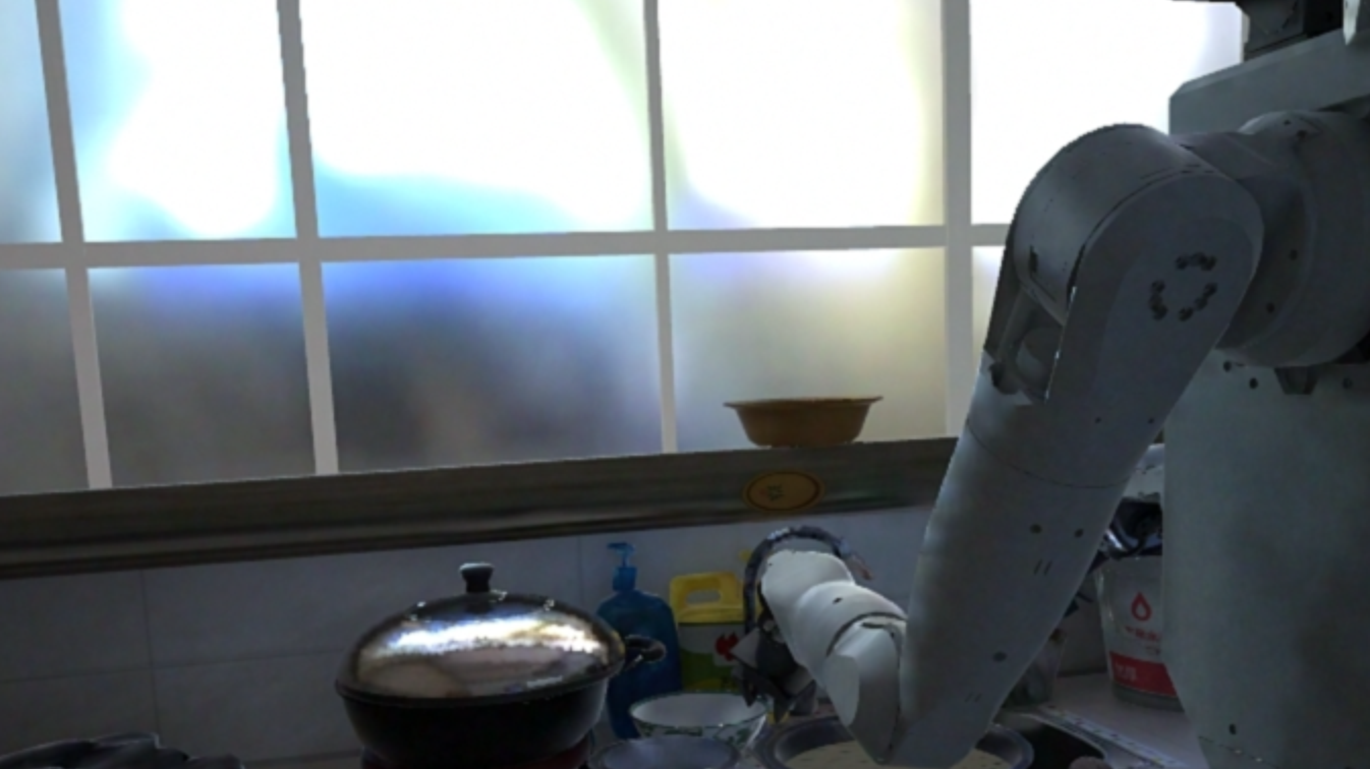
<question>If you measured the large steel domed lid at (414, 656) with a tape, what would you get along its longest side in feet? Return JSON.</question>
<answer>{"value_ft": 1.0}</answer>
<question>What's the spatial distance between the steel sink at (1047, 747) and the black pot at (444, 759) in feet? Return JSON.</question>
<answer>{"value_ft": 3.0}</answer>
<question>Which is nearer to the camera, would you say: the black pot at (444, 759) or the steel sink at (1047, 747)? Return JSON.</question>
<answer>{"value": "black pot"}</answer>
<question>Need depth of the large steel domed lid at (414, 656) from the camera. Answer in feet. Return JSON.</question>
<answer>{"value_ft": 4.5}</answer>
